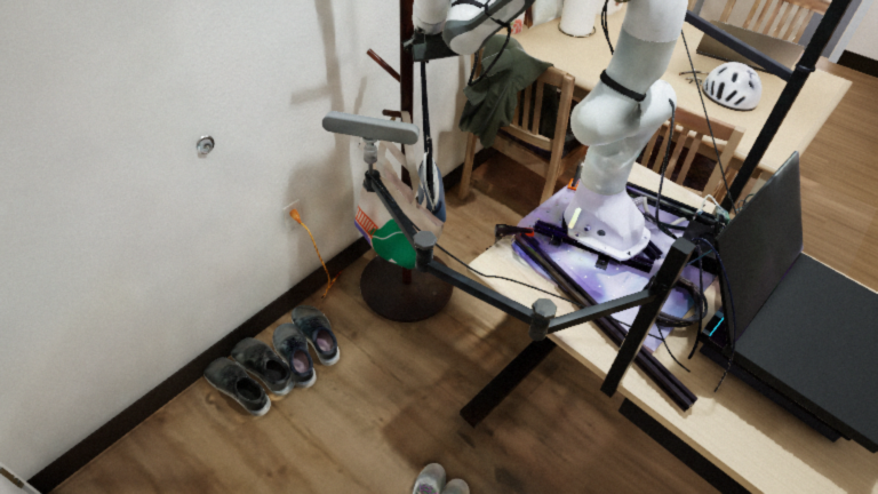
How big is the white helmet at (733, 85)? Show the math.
Actual size: about 19.8 cm
Endpoints: (706, 76), (761, 94)
Size in the image = sqrt((761 - 706)^2 + (94 - 76)^2) = 58 px
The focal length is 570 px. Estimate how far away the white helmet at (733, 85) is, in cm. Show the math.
Distance = focal length * actual size / size in the image = 570 * 19.8 / 58 = 194.6 cm
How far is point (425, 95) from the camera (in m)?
1.679
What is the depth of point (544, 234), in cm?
150.0
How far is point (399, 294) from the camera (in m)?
2.379
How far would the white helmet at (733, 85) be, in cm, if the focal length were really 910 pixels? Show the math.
Distance = focal length * actual size / size in the image = 910 * 19.8 / 58 = 310.7 cm
